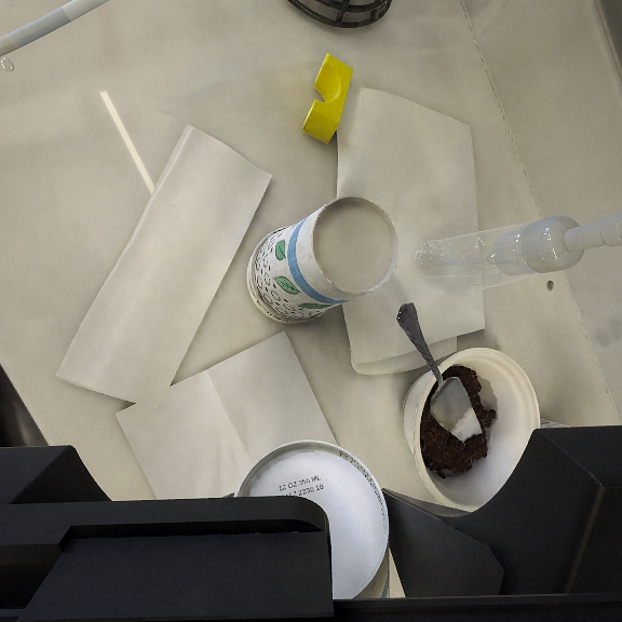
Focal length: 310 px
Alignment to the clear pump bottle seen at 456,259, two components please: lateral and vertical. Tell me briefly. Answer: That's 148 millimeters to the right and 77 millimeters up.
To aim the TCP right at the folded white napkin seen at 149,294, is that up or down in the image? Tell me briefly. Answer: Needs to go up.
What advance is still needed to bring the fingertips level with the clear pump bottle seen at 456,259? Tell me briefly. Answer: It's 195 millimeters.
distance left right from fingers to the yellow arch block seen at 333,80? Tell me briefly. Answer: For the yellow arch block seen at 333,80: 29 millimeters to the right.
